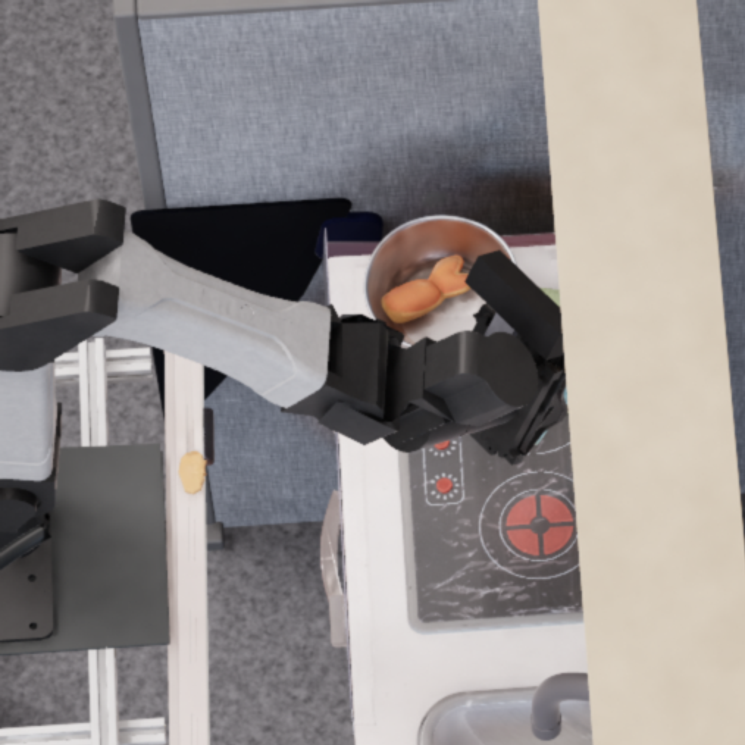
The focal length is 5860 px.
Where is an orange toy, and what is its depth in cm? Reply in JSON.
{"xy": [403, 309], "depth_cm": 452.0}
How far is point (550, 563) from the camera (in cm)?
445.0
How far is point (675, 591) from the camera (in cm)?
396.9
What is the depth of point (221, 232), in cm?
467.6
